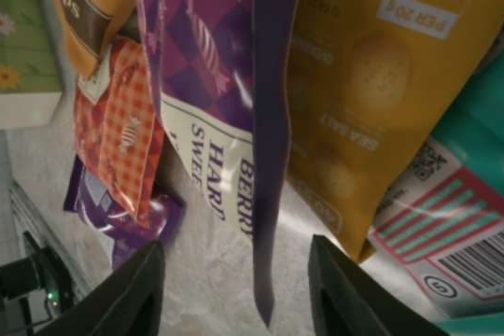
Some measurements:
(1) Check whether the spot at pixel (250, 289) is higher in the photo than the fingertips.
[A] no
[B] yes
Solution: A
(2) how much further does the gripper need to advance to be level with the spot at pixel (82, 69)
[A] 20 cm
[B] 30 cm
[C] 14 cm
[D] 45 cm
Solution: A
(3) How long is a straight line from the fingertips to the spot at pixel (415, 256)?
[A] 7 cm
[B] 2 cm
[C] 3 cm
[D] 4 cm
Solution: A
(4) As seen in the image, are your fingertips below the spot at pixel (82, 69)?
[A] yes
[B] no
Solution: A
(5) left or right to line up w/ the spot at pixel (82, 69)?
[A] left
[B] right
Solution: A
